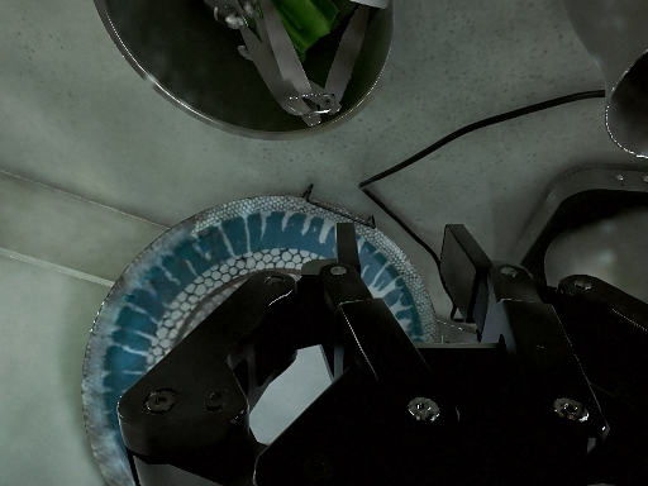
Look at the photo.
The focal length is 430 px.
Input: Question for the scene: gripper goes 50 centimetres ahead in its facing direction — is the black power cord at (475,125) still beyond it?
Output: No.
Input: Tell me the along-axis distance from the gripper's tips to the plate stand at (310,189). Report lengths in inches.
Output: Around 12.5 inches.
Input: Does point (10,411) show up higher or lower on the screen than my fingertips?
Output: Lower.
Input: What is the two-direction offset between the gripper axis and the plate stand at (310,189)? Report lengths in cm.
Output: 4.4 centimetres left / 8.2 centimetres down.
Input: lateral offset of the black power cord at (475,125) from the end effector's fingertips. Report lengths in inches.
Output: 3.8 inches right.
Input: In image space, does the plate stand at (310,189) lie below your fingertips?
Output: No.
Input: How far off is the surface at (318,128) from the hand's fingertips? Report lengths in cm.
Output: Around 15.1 centimetres.
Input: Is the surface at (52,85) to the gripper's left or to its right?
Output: Left.
